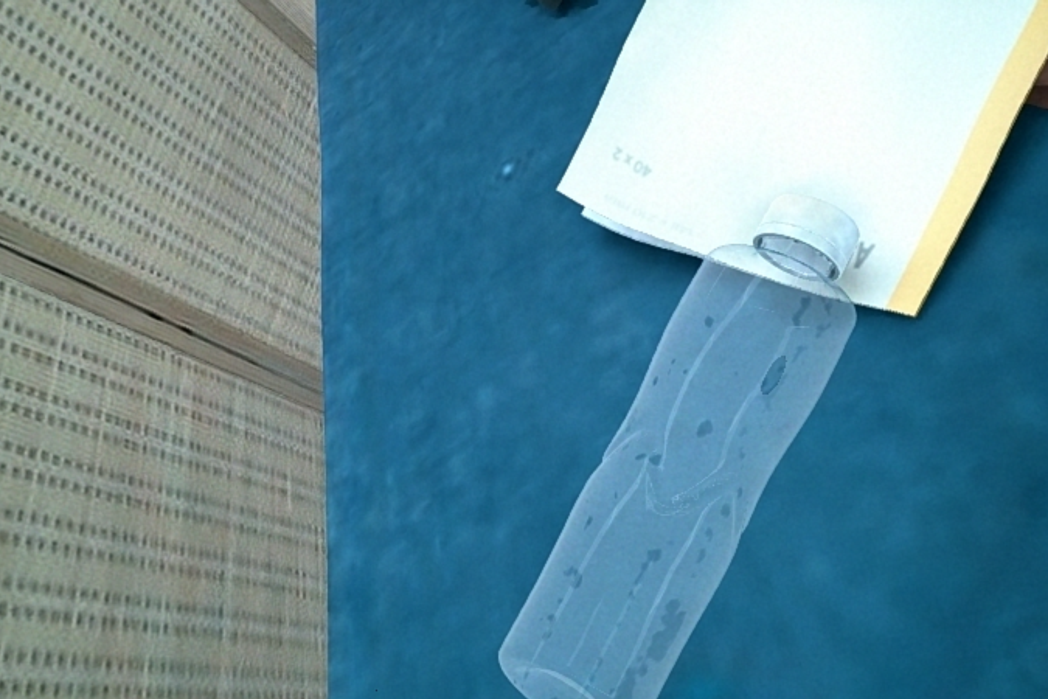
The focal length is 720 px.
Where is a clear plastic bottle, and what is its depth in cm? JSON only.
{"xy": [590, 651], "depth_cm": 21.1}
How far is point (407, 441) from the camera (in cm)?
35.9
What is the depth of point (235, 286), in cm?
98.1
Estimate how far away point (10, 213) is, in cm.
76.9
